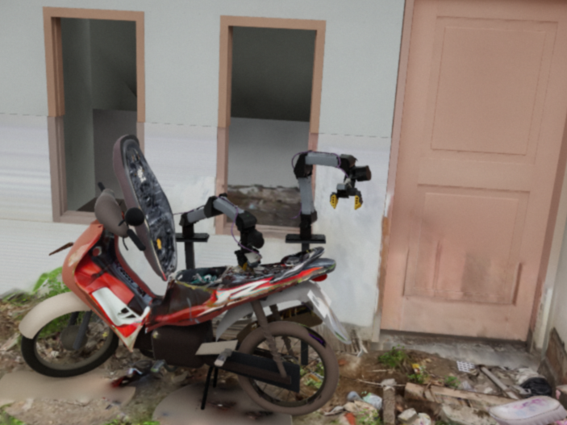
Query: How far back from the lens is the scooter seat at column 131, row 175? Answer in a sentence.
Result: The estimated depth of the scooter seat at column 131, row 175 from the camera is 2.91 m.
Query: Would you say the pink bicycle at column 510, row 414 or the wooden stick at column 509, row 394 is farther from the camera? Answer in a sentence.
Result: Comparing the wooden stick at column 509, row 394 and the pink bicycle at column 510, row 414, the more distant object is the wooden stick.
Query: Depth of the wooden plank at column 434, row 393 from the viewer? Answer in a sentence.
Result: The wooden plank at column 434, row 393 is at a depth of 3.32 m.
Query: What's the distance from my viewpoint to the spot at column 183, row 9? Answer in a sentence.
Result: The spot at column 183, row 9 is at a depth of 3.35 m.
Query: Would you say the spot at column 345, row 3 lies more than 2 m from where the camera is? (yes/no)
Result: Yes
